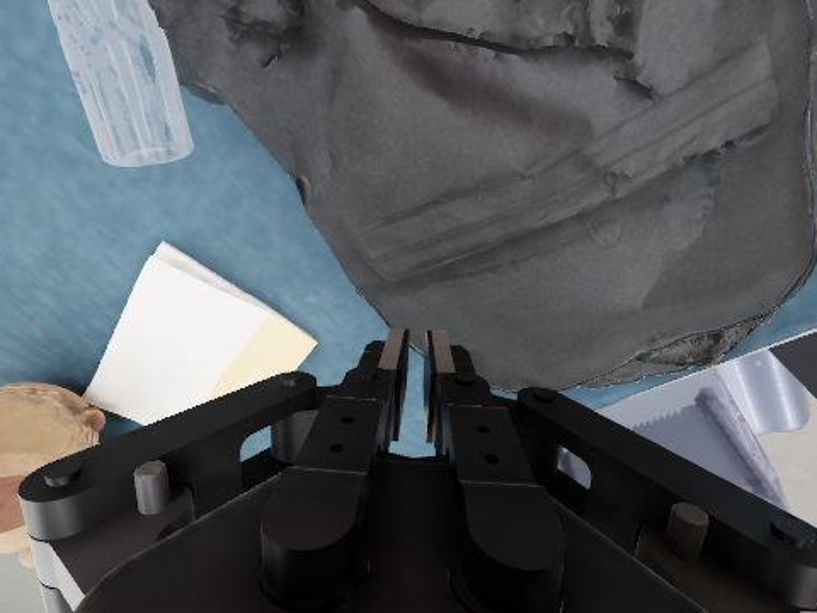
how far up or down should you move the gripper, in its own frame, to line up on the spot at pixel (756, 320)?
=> 0.040 m down
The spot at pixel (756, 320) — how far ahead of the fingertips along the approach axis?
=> about 0.183 m
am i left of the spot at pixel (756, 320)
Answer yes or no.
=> yes
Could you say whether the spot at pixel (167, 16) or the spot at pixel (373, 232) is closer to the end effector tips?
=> the spot at pixel (373, 232)
